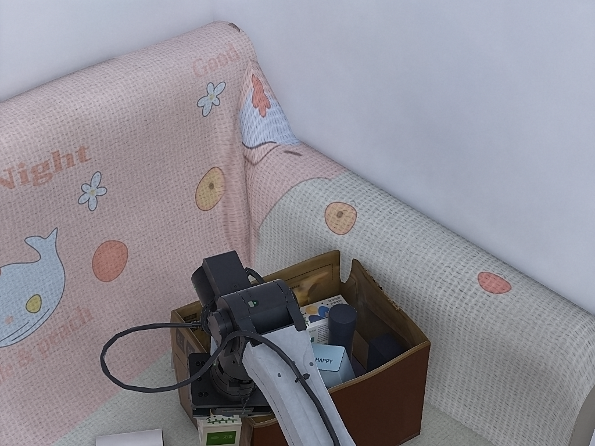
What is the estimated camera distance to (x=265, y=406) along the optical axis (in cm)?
113.6

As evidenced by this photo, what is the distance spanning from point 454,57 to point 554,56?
0.523 feet

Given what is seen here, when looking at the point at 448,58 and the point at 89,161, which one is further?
the point at 89,161

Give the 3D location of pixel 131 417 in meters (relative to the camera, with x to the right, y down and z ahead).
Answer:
(-0.255, 0.299, 1.516)

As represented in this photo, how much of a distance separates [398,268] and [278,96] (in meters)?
0.380

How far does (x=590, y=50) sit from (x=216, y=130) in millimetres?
674

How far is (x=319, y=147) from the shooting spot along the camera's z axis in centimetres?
162.0

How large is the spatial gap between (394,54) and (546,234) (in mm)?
330

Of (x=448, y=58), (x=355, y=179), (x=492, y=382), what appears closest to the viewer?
(x=448, y=58)

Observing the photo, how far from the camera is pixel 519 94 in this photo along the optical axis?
1.268m

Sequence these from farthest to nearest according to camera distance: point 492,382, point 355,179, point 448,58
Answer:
1. point 355,179
2. point 492,382
3. point 448,58

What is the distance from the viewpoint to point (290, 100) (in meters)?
1.623

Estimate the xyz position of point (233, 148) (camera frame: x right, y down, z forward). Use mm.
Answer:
(-106, -124, 1640)

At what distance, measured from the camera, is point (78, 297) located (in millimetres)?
1537

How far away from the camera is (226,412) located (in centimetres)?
111.6

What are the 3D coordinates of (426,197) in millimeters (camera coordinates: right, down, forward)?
(194, -38, 1482)

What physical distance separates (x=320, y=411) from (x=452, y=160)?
596 millimetres

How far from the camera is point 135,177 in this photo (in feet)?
5.077

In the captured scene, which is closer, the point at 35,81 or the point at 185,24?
the point at 35,81

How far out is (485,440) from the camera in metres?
1.483

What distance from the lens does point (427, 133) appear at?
1423 mm

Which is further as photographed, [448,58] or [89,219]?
[89,219]

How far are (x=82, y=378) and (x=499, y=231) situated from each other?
0.678 meters
